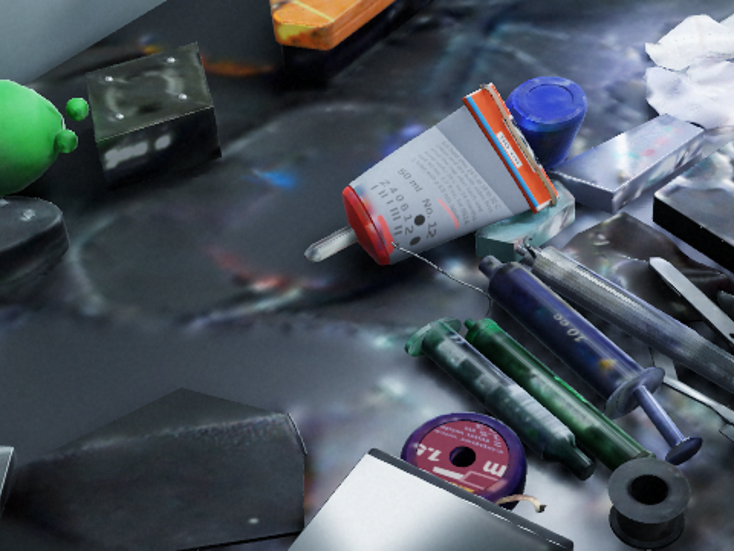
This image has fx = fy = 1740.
From the camera, how far is the spot at <468, 531>?
Answer: ~61.3 cm.
What's the camera depth reading for the spot at <158, 502>?
Answer: ~68.7 cm.
distance from camera to the blue syringe located at <598, 351>?
Answer: ~70.5 cm.
Work out how far the clear syringe located at <560, 274> is from the camera's viewpoint.
Answer: ~74.1 cm.
I'd like the distance from the camera to the green syringe located at <523, 421>.
Answer: ~69.0 cm.
Camera distance of the dark grey wedge located at <201, 479>?
Answer: ~69.3 cm.
Checking: how far is the spot at <178, 443> from my camera right now?
Answer: ~70.8 cm.
What's the camera depth reading for the spot at <118, 449>?
Answer: ~70.7 cm.
